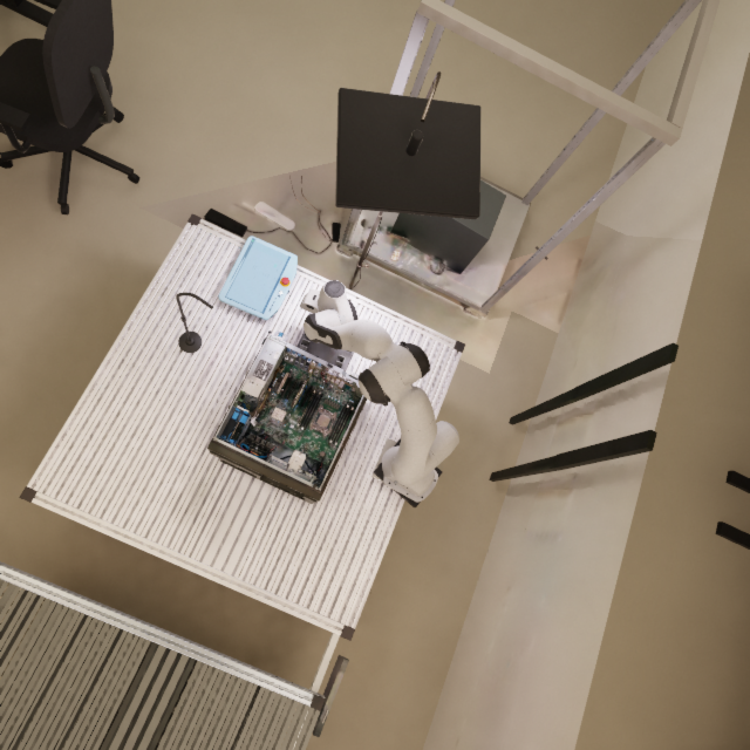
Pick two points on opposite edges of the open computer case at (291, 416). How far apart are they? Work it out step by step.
Real span: about 46.8 cm
Edge pixels: (260, 480), (320, 359)
Span in the image = sqrt((320 - 260)^2 + (480 - 359)^2) = 135 px
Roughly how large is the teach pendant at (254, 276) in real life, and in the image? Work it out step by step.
Real span: about 23.2 cm
Edge pixels: (233, 267), (289, 291)
Span in the image = sqrt((289 - 233)^2 + (291 - 267)^2) = 61 px
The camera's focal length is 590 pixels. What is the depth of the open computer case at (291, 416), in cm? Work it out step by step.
Depth = focal length * real span / span in the image = 590 * 46.8 / 135 = 204.5 cm
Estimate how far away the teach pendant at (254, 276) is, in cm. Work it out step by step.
Depth = focal length * real span / span in the image = 590 * 23.2 / 61 = 224.4 cm
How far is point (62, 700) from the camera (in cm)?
183.8
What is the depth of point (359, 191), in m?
1.604
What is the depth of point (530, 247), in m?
3.440
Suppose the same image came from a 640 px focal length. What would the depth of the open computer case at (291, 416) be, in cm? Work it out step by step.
Depth = focal length * real span / span in the image = 640 * 46.8 / 135 = 221.9 cm
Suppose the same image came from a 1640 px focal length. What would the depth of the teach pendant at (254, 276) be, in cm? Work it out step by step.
Depth = focal length * real span / span in the image = 1640 * 23.2 / 61 = 623.7 cm
